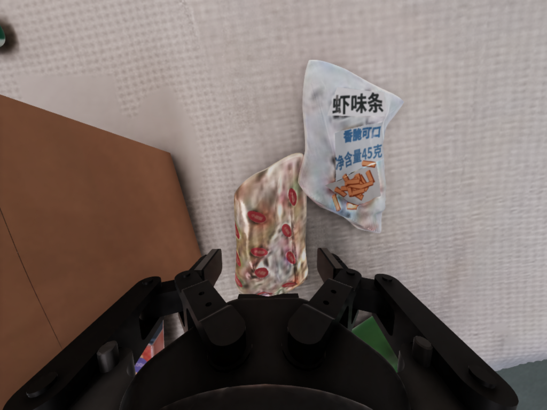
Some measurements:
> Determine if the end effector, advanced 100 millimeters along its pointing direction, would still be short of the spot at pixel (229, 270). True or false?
False
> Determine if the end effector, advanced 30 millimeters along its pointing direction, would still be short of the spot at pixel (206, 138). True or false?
True
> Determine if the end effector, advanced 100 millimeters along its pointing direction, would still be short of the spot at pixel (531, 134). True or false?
False
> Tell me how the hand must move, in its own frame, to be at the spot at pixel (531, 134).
Right: 318 millimeters, up: 124 millimeters, forward: 61 millimeters
